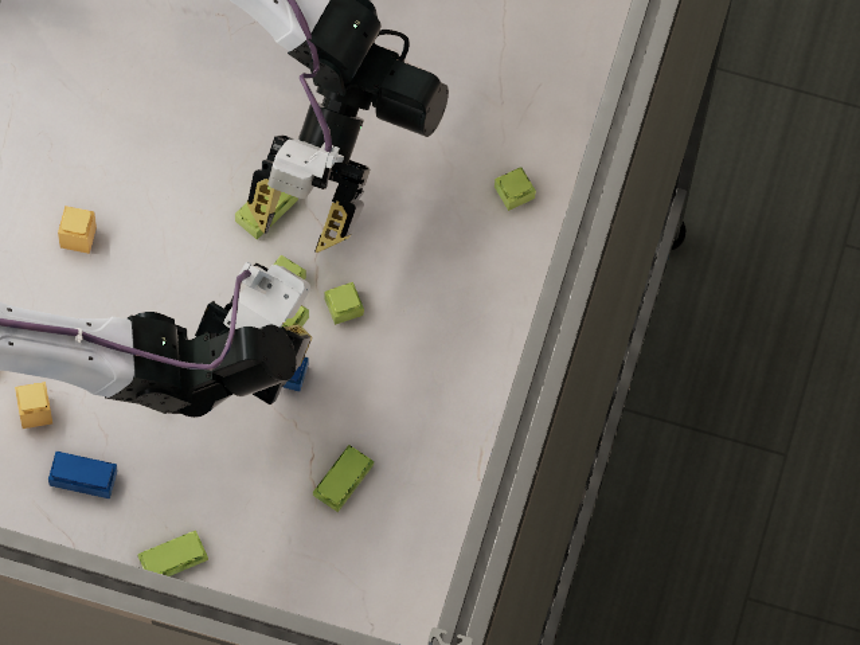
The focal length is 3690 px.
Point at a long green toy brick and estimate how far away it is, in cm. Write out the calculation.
Pixel: (344, 470)
Edge pixels: (324, 503), (362, 453)
Apparent span = √((362 - 324)² + (503 - 453)²) = 63 px
Physical span ≈ 6.5 cm
Depth = focal length × physical span / apparent span = 3690 × 6.5 / 63 = 380.7 cm
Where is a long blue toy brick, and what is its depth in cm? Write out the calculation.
Pixel: (67, 469)
Edge pixels: (51, 467), (113, 481)
Apparent span = √((113 - 51)² + (481 - 467)²) = 64 px
Physical span ≈ 6.5 cm
Depth = focal length × physical span / apparent span = 3690 × 6.5 / 64 = 374.8 cm
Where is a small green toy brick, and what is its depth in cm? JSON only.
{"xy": [351, 304], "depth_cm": 380.0}
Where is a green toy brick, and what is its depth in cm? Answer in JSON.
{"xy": [160, 561], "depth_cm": 369.8}
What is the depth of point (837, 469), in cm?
460.4
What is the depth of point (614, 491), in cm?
459.1
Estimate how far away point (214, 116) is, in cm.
391.1
